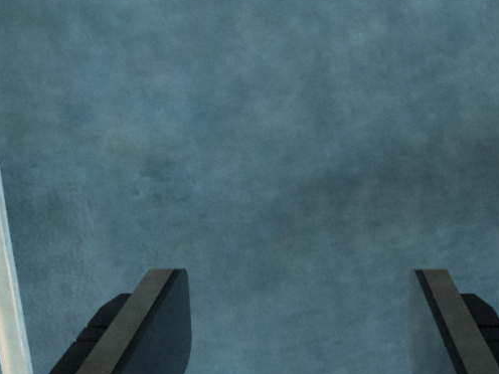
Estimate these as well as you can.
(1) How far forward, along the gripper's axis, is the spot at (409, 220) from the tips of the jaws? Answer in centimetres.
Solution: roughly 10.6 centimetres
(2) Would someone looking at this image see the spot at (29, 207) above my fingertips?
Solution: yes
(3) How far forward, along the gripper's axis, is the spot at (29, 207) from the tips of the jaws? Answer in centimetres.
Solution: roughly 10.7 centimetres
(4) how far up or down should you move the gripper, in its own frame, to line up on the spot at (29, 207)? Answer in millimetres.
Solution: down by 18 millimetres
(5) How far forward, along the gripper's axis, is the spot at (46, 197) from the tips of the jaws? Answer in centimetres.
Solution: roughly 10.8 centimetres
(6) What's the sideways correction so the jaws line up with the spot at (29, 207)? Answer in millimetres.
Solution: left by 118 millimetres
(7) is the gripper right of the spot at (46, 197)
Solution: yes
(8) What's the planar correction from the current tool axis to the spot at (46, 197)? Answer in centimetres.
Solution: left by 11.0 centimetres, down by 1.3 centimetres
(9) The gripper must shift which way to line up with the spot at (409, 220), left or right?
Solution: right
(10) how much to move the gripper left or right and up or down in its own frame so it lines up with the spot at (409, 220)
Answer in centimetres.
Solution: right by 4.3 centimetres, down by 2.3 centimetres
